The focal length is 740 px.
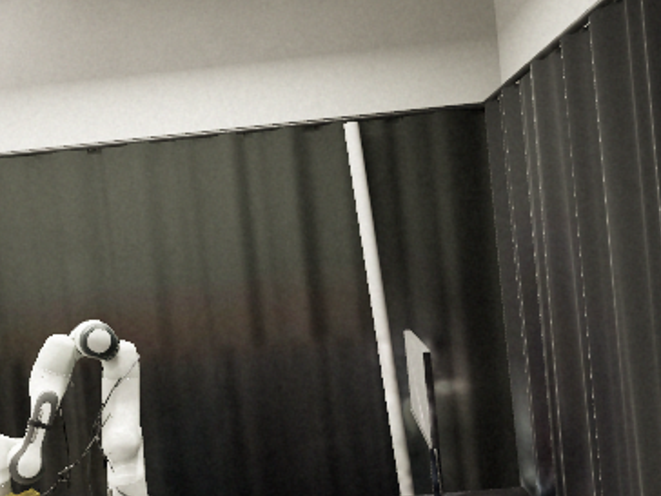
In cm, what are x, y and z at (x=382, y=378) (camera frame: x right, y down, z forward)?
(21.2, 54.2, 305.3)

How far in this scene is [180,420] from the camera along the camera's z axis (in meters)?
3.055

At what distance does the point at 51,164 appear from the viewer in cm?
303.3

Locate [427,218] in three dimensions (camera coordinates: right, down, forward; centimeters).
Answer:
(39.4, -11.7, 303.8)

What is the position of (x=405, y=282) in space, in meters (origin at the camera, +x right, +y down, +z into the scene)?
(0.309, 0.144, 3.061)

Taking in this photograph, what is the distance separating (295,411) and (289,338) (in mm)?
305

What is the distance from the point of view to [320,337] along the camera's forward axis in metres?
3.049

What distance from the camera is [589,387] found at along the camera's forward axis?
6.933 ft

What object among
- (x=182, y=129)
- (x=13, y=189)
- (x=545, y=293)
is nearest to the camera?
(x=545, y=293)

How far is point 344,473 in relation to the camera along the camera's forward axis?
10.071 ft

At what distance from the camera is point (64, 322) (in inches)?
120.17

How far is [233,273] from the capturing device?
3.033 metres

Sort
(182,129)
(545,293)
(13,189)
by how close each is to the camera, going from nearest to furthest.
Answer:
(545,293)
(13,189)
(182,129)

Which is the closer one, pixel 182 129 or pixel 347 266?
pixel 347 266

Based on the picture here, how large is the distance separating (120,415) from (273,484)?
106.2 centimetres

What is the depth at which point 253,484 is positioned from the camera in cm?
304.0

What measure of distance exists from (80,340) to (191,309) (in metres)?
0.928

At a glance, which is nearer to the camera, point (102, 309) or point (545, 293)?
point (545, 293)

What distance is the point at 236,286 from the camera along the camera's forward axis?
119.25 inches

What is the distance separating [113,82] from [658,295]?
246.2 centimetres

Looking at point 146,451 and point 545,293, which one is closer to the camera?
point 545,293

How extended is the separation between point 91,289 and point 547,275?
5.963ft

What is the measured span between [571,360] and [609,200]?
62.6 cm
